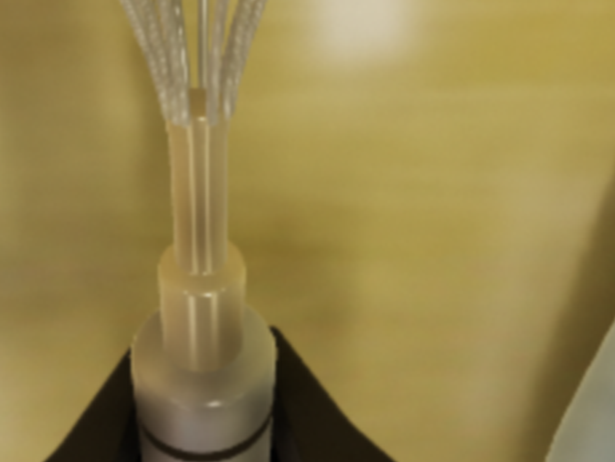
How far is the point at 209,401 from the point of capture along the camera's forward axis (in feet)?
0.26

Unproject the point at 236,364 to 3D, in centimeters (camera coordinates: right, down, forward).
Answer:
(-1.0, 1.6, 8.2)

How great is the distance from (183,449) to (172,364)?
0.01 m

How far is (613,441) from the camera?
14.7 cm

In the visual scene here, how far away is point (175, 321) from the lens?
0.08m

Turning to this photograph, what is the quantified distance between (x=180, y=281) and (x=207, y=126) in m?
0.02

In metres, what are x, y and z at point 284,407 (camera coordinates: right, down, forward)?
(-0.004, 0.021, 0.082)

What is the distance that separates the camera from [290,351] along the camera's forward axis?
0.10 metres

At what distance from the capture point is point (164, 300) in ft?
0.25

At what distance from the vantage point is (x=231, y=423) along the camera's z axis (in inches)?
3.21

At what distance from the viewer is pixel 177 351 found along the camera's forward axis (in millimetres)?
79

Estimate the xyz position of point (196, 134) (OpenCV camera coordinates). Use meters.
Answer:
(-0.011, -0.010, 0.062)

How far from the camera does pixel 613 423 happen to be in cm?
14.5

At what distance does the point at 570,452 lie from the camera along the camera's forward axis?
158 mm
